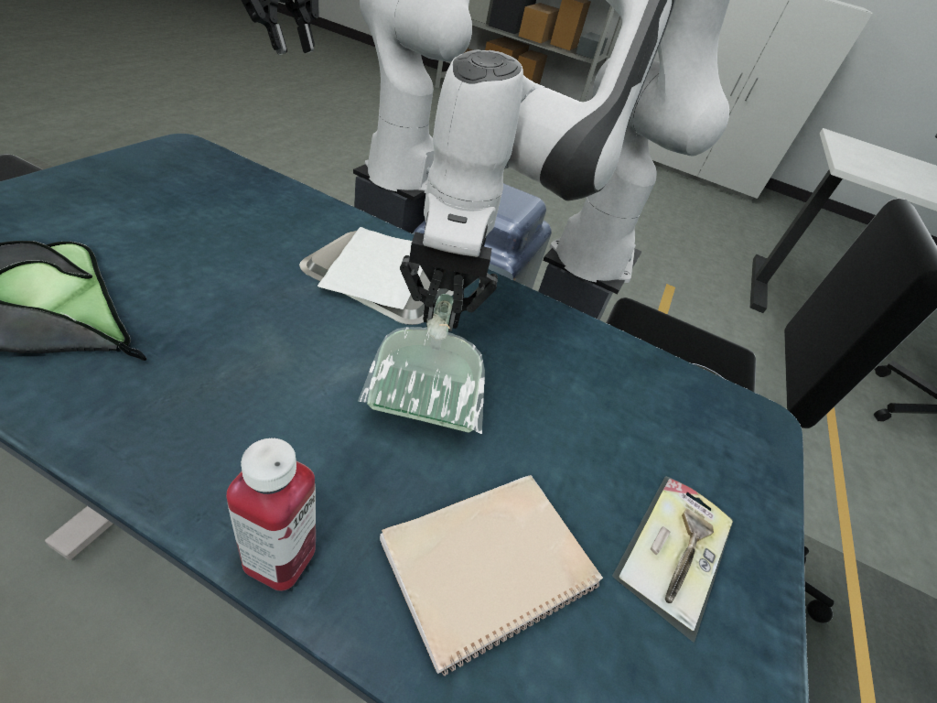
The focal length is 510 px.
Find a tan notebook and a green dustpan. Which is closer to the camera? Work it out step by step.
Tan notebook: at (513, 571), depth ≈ 56.0 cm
Green dustpan: at (444, 380), depth ≈ 66.8 cm
Depths: 56.0 < 66.8
Closer: tan notebook
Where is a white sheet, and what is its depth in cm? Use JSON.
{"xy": [363, 259], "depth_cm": 92.3}
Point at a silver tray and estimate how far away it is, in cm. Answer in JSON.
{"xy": [321, 257], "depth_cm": 90.6}
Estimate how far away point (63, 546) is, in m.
1.156
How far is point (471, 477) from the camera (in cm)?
65.4
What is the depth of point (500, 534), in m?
0.589
